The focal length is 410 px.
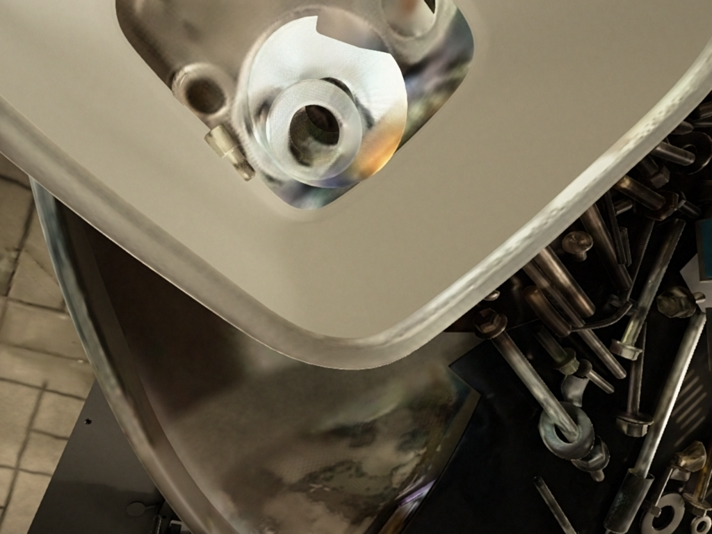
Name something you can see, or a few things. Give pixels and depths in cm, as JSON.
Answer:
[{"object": "thick dark bolt", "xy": [664, 199], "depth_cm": 15.3}]

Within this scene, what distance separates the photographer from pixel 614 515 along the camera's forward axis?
19.2cm

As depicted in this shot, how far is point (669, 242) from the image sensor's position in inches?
6.44

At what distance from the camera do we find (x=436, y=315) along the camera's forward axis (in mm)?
64

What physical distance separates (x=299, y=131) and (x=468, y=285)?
69 mm

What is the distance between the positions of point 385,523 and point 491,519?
48 mm

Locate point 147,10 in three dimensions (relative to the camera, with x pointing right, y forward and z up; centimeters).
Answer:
(-5.1, 10.0, 6.2)

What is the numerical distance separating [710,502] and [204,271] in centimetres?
29.7

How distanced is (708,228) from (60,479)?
0.848 m

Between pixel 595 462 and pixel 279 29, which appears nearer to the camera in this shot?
pixel 279 29

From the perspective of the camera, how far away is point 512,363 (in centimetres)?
15.2

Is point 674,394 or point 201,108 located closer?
point 201,108

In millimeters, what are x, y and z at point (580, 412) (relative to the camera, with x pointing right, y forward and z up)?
(91, 167, -59)

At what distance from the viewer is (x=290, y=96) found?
10.5 cm

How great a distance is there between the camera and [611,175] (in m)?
0.063

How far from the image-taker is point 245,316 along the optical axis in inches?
2.29

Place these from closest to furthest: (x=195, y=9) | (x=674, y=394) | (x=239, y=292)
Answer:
(x=239, y=292) → (x=195, y=9) → (x=674, y=394)

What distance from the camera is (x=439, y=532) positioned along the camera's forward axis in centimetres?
17.1
